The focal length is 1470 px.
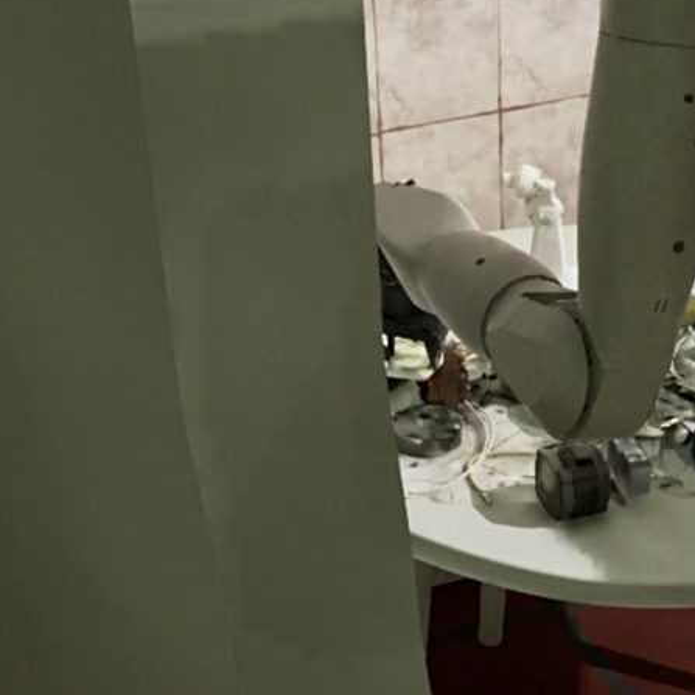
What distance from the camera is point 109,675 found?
5.269ft

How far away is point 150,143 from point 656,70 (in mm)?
381

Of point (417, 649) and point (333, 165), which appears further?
point (417, 649)

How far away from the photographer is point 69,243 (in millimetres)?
1262

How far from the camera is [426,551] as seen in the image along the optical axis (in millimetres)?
1625

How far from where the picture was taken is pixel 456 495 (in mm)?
1691

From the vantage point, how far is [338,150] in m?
1.17

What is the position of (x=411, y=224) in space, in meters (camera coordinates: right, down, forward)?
(0.065, -0.125, 1.498)

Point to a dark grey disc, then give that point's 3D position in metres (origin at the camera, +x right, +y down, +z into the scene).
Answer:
[433, 425], at (0.103, 0.093, 1.778)

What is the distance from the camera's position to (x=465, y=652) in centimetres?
252.7

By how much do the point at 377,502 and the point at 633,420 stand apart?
0.25m

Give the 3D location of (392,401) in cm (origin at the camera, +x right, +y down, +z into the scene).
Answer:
(5.7, 6.9, 188.2)

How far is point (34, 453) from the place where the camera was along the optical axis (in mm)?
1501

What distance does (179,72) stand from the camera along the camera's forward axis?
109.4 centimetres

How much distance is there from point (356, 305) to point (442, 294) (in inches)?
7.03

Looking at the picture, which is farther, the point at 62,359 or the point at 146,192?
the point at 62,359

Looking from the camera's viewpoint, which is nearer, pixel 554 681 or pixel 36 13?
pixel 36 13

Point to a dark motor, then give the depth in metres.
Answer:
(563,487), 1.604 metres

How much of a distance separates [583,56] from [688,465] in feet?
2.87
